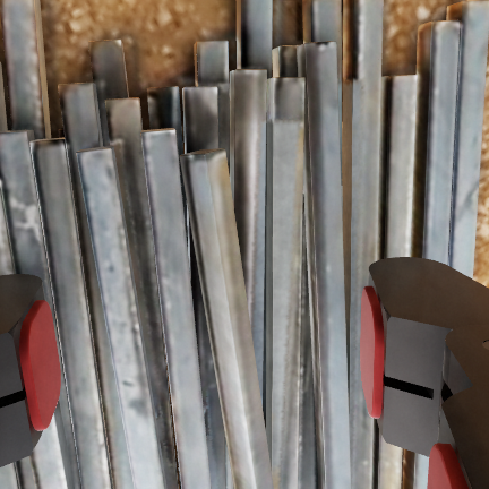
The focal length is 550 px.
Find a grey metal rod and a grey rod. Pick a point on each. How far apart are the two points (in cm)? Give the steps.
Grey metal rod: at (220, 248), depth ≈ 18.2 cm
Grey rod: at (32, 264), depth ≈ 19.0 cm
Gap across the image ≈ 6.5 cm
Depth gap = 19.0 − 18.2 = 0.8 cm
Straight-line distance = √(gap across the image² + depth gap²) = √(6.5² + 0.8²) = 6.5 cm
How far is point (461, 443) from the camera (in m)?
0.090
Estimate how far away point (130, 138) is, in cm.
18.4
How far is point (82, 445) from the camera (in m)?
0.209
